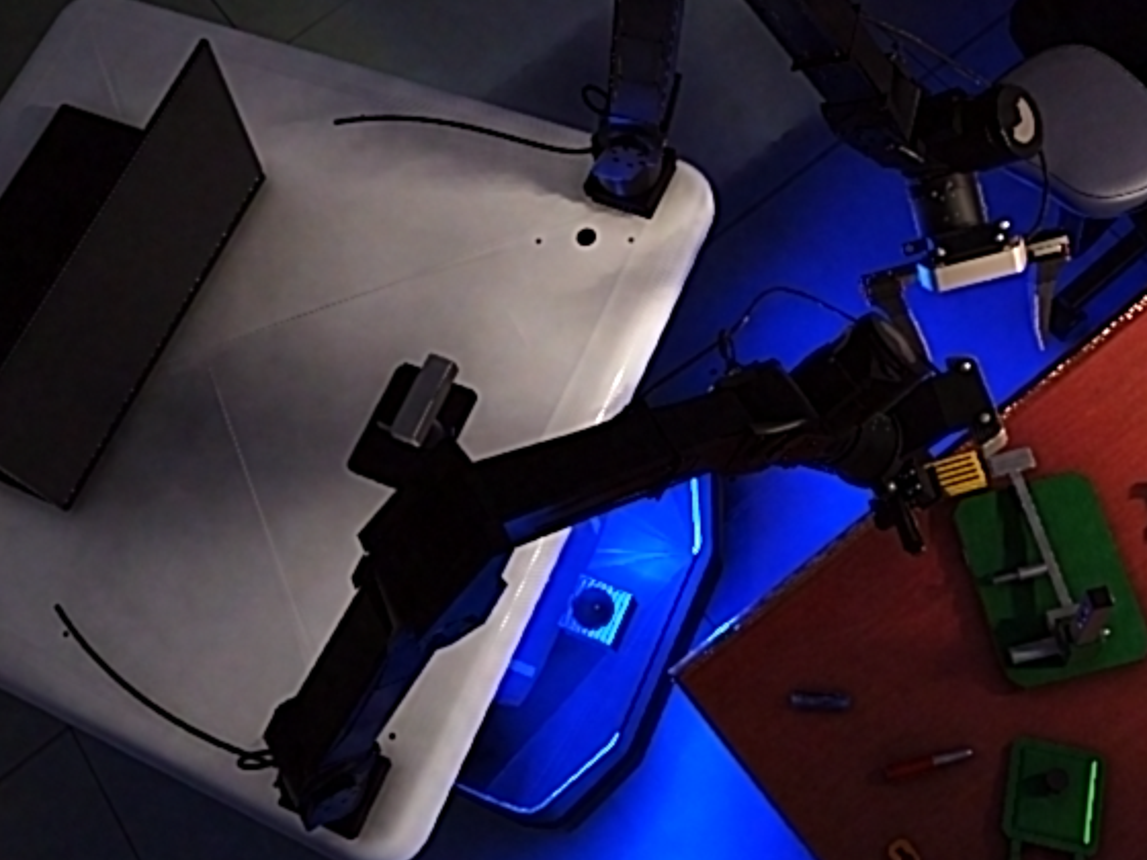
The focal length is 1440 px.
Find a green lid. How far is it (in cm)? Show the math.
Pixel: (1037, 795)
Endpoints: (1004, 808), (1099, 823)
Apparent size = sqrt((1099 - 1004)^2 + (823 - 808)^2) = 96 px
Actual size ≈ 6.7 cm
Distance from the camera = focal length * actual size / apparent size = 1440 * 6.7 / 96 = 100.5 cm
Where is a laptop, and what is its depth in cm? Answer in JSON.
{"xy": [101, 244], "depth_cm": 117.0}
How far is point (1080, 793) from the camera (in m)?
1.05
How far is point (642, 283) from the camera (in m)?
1.32
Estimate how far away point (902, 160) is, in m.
1.16
